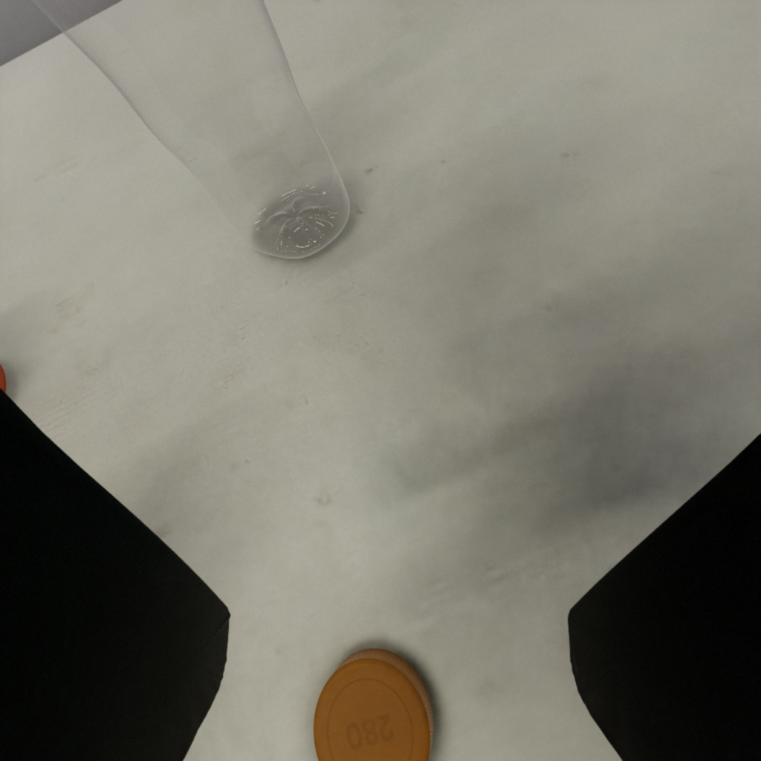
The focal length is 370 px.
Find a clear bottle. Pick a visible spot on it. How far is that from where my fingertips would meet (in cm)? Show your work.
Where the fingertips would meet: at (396, 595), depth ≈ 7.0 cm
Clear bottle: at (240, 91), depth ≈ 12.8 cm
Ahead = object depth - fingertip depth = 12.8 - 7.0 = 5.8 cm
Right of the fingertips ≈ -5.1 cm
Down from the fingertips ≈ -14.0 cm
Straight-line distance = sqrt(ahead^2 + right^2 + down^2) = sqrt(5.8^2 + (-5.1)^2 + (-14.0)^2) = 16.0 cm
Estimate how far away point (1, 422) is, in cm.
2.9
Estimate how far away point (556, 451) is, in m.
0.148
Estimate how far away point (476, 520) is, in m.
0.146
